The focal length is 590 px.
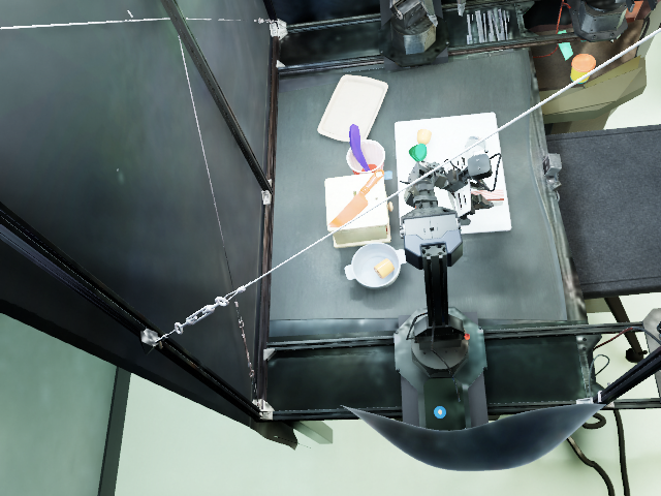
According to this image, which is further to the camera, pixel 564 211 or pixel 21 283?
pixel 564 211

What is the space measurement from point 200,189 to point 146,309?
0.337 metres

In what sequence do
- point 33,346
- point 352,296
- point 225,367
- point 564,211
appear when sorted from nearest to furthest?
point 225,367, point 352,296, point 564,211, point 33,346

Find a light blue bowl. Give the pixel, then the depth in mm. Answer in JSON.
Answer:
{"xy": [359, 264], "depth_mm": 1497}

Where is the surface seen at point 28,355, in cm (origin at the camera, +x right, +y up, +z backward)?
(-89.6, -32.0, -173.9)

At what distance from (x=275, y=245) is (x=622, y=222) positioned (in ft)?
3.068

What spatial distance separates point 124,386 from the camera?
2253 millimetres

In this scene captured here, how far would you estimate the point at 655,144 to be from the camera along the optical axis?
165.8cm

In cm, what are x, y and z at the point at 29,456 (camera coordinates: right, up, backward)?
(-87.9, -60.7, -171.1)

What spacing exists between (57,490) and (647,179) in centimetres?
197.5

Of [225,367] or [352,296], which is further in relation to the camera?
[352,296]

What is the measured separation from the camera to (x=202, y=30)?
123.3 cm

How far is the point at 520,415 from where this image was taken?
1.160 meters

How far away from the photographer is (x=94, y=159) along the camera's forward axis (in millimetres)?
776

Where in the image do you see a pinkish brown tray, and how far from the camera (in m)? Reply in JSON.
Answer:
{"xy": [362, 105], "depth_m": 1.710}

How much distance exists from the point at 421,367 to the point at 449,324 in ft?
0.552

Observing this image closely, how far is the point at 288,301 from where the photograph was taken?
150.1cm

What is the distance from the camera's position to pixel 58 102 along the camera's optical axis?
705mm

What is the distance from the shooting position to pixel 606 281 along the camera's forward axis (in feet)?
5.000
